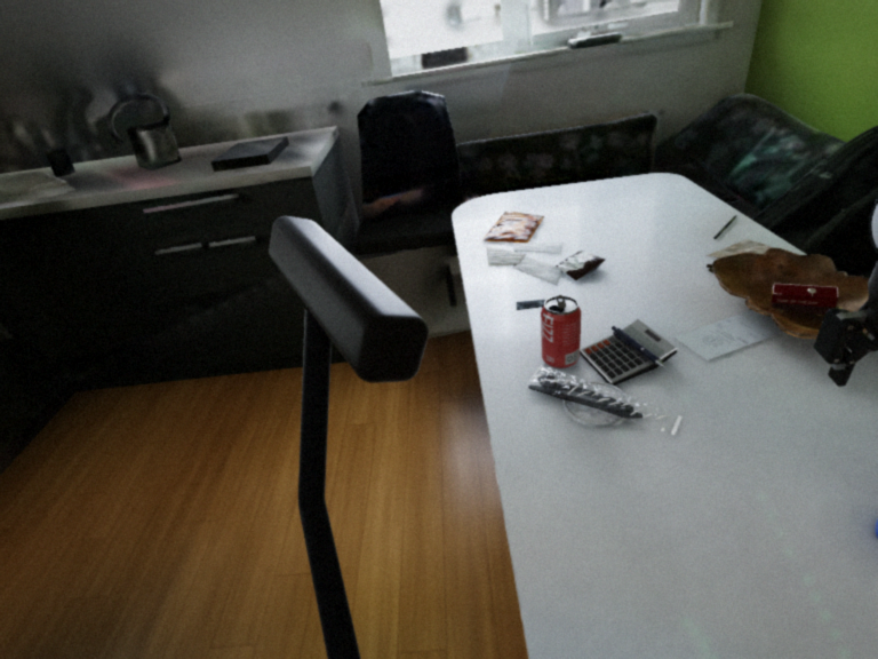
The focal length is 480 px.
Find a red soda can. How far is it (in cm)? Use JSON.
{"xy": [564, 355], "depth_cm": 83.6}
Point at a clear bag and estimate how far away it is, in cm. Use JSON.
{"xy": [607, 399], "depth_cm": 76.3}
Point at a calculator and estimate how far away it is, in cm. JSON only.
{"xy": [629, 362], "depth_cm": 83.1}
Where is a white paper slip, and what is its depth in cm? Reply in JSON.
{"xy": [731, 338], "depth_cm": 86.8}
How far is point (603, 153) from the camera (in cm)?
211.6
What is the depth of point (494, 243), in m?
1.346
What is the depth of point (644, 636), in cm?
49.7
